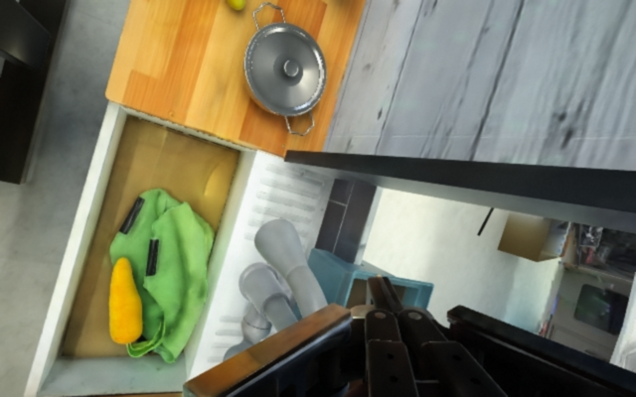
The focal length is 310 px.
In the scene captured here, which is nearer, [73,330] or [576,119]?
[576,119]

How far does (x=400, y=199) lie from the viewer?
4.038 feet

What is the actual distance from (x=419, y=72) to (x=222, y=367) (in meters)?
0.29

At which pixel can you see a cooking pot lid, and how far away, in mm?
(280, 47), 340 mm

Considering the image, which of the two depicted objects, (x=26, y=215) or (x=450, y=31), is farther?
(x=26, y=215)

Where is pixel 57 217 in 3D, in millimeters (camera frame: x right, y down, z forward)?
(-644, 48, 760)

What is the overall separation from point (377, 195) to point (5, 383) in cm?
104.6

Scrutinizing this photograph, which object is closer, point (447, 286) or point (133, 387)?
point (133, 387)

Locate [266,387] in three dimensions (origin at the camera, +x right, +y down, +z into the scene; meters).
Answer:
(-0.013, 0.050, 0.081)

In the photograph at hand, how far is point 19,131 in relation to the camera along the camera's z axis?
676 millimetres

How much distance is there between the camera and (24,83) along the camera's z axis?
0.67 meters

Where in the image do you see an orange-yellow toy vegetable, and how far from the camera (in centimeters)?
(125, 328), 37.8 centimeters

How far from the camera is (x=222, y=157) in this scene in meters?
0.46

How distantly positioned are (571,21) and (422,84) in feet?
0.37

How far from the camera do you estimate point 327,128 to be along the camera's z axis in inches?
16.32

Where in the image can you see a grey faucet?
(280, 236)

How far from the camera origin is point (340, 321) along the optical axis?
0.360 feet

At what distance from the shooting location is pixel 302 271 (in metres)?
0.22

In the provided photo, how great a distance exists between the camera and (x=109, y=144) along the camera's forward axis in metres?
0.32

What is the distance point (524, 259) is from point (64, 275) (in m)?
1.95
